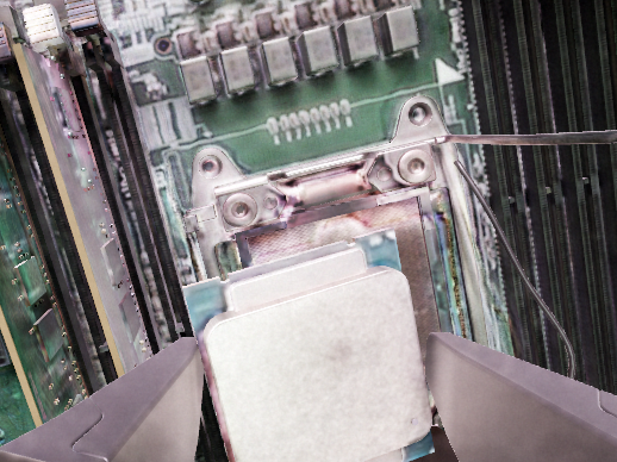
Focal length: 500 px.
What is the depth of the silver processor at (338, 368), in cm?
10.0
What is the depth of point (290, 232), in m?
0.14
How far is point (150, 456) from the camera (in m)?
0.07
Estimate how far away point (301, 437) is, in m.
0.10
